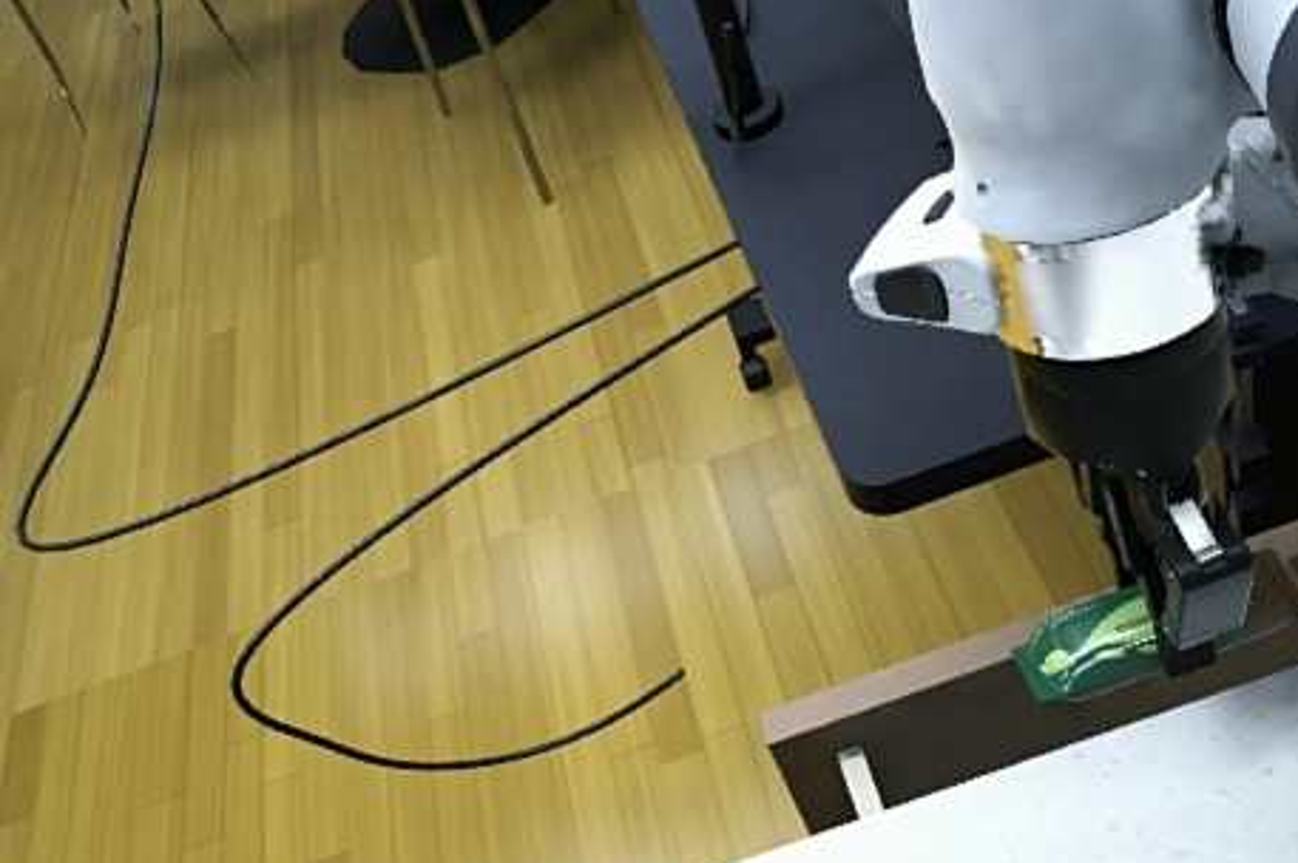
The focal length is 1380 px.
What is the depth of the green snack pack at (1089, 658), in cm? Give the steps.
Real span: about 4.0 cm
Edges: (1071, 608), (1102, 692)
Apparent span = sqrt((1102 - 1071)^2 + (692 - 608)^2) = 90 px
Depth = focal length * real span / apparent span = 1380 * 4.0 / 90 = 61.3 cm
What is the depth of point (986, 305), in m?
0.464
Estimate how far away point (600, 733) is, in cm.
171.0
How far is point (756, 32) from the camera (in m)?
0.974
